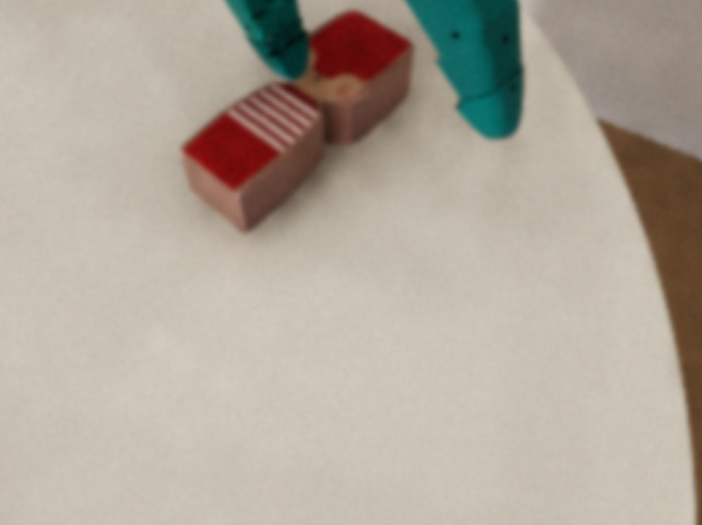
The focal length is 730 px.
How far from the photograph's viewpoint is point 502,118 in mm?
129

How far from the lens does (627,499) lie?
163 millimetres

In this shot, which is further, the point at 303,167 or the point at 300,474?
the point at 303,167

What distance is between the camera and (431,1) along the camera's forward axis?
4.56 inches

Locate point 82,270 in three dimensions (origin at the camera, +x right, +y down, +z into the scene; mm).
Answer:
(-74, 3, 193)

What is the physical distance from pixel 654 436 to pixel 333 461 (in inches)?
3.18

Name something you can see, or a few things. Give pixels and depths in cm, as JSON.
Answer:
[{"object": "red striped block", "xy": [273, 167], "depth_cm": 18.6}]

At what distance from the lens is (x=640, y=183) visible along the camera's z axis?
3.629 ft

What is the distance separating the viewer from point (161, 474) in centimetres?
16.6

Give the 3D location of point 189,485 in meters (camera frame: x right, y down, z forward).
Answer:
(-0.039, 0.053, 0.165)

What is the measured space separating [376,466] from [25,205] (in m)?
0.126

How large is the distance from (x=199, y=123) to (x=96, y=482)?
11.0 centimetres

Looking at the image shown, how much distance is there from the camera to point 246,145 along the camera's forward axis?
18.8cm

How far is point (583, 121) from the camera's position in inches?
8.65

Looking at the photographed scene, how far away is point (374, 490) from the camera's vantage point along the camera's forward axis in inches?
6.51

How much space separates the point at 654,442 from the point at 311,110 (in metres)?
0.126
